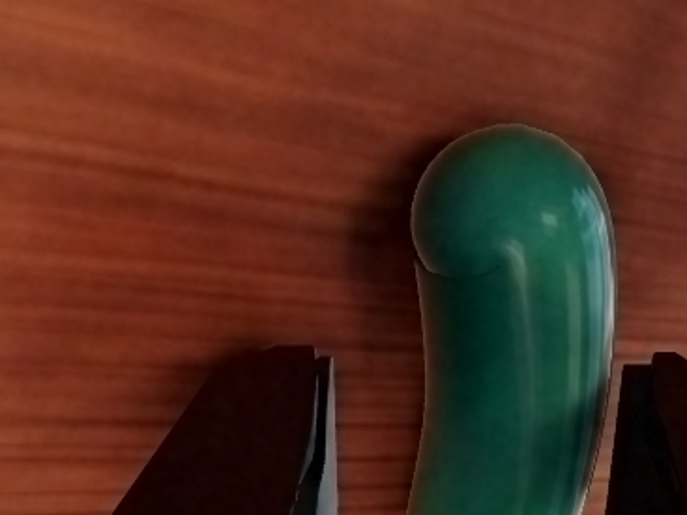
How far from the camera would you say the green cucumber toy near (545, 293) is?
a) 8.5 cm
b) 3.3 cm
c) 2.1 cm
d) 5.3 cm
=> a
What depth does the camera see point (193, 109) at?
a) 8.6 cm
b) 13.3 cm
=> a
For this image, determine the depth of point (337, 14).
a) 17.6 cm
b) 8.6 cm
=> b
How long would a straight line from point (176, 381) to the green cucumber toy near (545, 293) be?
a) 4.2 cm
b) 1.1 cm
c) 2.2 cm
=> a
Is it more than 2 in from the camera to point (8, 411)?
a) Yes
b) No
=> a
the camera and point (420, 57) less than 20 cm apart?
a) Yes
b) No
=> a
